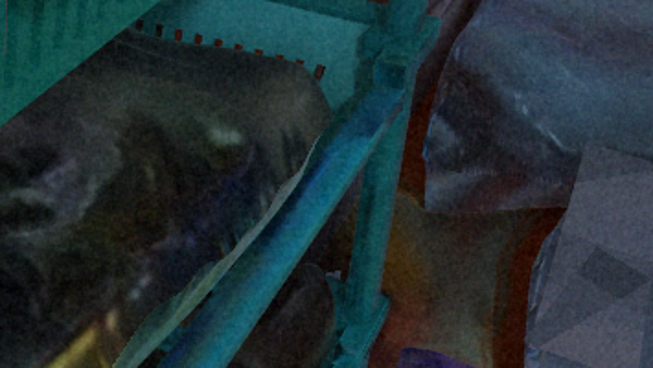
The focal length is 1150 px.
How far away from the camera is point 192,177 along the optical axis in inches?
13.47

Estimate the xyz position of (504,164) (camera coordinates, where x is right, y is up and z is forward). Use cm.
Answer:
(14.4, 1.6, 93.3)

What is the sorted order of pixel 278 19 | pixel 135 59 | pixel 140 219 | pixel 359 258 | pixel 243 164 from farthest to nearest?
pixel 359 258, pixel 278 19, pixel 135 59, pixel 243 164, pixel 140 219

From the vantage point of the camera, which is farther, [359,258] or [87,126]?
[359,258]

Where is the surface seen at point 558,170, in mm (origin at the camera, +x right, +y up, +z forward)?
(197, 12, 978)

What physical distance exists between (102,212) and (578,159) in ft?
2.369

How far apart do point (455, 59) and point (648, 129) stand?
0.581 ft

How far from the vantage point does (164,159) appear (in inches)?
13.41

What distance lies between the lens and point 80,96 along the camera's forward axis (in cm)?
35.2

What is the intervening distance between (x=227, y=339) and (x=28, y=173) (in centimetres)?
7.9

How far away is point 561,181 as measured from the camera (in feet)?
3.206

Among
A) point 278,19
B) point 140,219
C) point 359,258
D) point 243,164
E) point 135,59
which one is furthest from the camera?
point 359,258

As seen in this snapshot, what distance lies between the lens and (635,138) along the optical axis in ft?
3.237

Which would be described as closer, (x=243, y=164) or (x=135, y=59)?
(x=243, y=164)

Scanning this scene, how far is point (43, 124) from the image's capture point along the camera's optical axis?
0.337 metres

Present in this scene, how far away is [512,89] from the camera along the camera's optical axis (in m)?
0.971

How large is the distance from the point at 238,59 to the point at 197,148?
62mm

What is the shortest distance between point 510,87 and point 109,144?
676 mm

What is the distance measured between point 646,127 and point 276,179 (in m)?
0.682

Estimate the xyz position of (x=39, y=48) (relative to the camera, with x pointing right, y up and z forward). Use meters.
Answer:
(-0.050, 0.023, 0.198)

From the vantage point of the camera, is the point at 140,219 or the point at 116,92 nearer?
the point at 140,219

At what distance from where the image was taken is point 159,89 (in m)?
0.366

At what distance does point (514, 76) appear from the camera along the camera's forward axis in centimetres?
98.3
